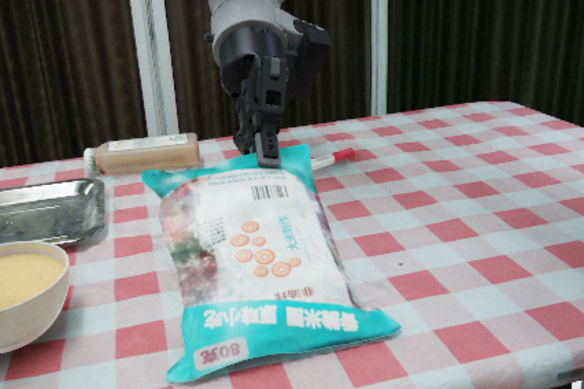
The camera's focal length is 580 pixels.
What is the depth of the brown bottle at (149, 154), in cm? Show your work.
Actual size ≈ 14.2 cm
Edges: (96, 160), (199, 149)
Apparent size = √((199 - 96)² + (160 - 149)²) = 104 px
Distance from the camera = focal length · actual size / apparent size = 580 · 14.2 / 104 = 79.2 cm
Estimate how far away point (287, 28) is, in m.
0.65
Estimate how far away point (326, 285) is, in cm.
45.0
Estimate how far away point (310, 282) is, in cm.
45.0
